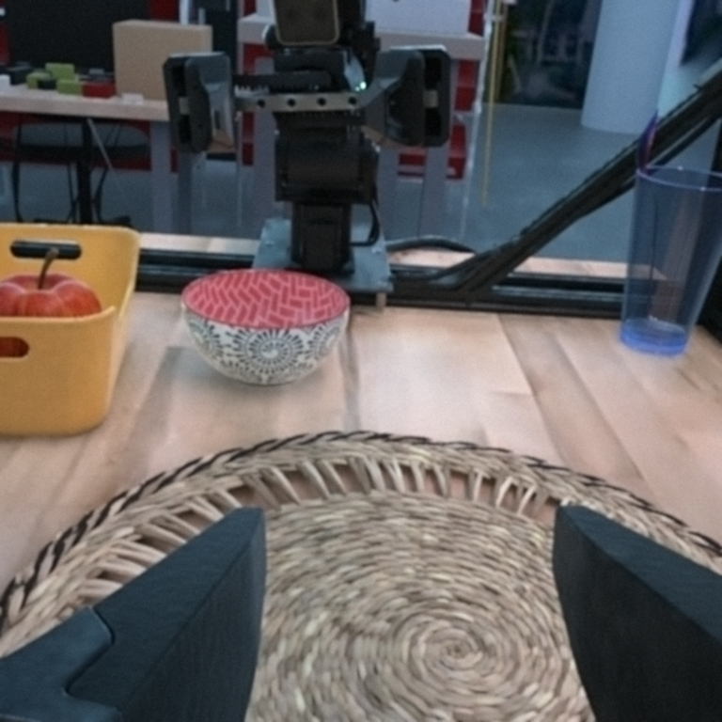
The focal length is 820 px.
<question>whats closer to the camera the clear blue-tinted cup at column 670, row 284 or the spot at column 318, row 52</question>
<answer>The spot at column 318, row 52</answer>
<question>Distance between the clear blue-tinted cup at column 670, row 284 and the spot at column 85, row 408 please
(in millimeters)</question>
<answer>Around 457 millimeters</answer>
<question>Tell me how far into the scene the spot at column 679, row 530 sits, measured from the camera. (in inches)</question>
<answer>Around 17.7 inches</answer>
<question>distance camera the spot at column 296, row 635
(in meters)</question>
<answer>Around 0.359 meters</answer>
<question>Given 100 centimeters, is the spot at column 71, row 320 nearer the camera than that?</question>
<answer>Yes</answer>
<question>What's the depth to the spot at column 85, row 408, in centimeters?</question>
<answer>Around 49.8 centimeters</answer>
